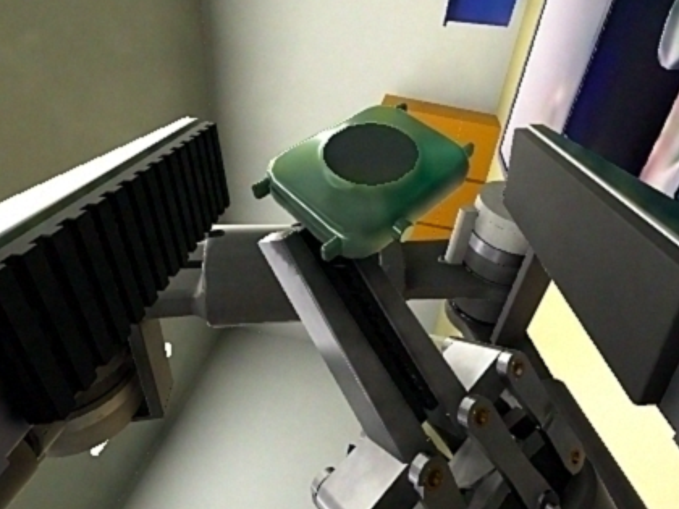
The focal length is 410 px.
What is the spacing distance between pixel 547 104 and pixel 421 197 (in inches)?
31.72

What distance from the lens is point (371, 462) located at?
0.119 metres

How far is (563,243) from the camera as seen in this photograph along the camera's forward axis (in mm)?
66

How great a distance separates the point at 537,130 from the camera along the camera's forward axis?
8.5 centimetres

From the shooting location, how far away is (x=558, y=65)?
707 millimetres

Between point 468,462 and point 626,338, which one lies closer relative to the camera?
point 626,338

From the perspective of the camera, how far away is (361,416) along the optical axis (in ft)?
0.397

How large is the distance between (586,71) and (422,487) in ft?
2.259

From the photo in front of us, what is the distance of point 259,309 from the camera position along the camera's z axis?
12.79 inches

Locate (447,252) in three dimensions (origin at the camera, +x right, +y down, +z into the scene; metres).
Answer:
(0.101, -0.002, 0.361)

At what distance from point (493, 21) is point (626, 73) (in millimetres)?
333

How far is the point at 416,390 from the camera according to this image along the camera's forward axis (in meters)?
0.115

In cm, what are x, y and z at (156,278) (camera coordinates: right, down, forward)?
(-2.9, 0.4, 7.5)

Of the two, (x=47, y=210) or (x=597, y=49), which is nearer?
(x=47, y=210)

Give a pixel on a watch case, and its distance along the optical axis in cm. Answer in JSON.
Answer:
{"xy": [348, 180], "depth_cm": 9.7}

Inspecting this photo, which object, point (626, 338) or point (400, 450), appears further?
point (400, 450)

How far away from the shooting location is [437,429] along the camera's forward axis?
0.465 ft

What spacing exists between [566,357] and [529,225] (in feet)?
6.335
